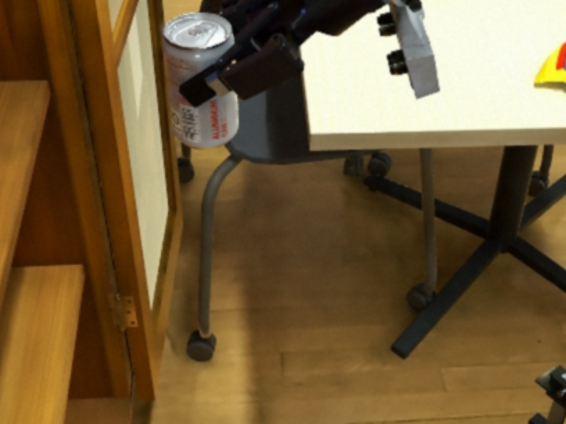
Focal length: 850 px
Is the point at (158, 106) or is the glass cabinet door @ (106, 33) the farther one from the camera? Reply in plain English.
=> Between the point at (158, 106) and the glass cabinet door @ (106, 33), the object deeper in the scene is the point at (158, 106).
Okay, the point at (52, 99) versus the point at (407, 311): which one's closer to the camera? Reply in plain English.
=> When the point at (52, 99) and the point at (407, 311) are compared by distance to the camera, the closer is the point at (52, 99).
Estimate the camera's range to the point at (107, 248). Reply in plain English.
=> The point at (107, 248) sits 4.1 feet from the camera.
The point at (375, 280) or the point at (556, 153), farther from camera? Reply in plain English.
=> Given the point at (375, 280) and the point at (556, 153), the farther one from the lens is the point at (556, 153).
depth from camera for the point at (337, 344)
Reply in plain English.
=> Relative to the camera, the point at (337, 344) sits at a depth of 5.6 feet.
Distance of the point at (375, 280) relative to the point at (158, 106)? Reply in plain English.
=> A straight line from the point at (158, 106) to the point at (375, 280) would be 2.1 feet long.
